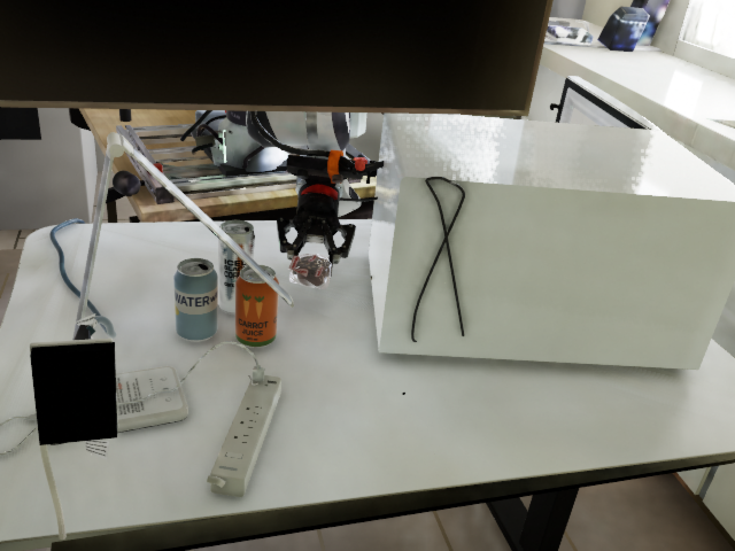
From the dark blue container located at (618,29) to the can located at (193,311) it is 218.5 cm.
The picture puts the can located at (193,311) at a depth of 105.9 cm.
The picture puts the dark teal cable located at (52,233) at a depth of 133.8 cm.
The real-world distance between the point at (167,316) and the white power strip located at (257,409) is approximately 31.1 cm.
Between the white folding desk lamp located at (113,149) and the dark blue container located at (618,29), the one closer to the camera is the white folding desk lamp.
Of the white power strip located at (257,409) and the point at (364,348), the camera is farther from the point at (364,348).
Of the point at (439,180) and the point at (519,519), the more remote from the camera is the point at (519,519).
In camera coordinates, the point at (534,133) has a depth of 120.4 cm.
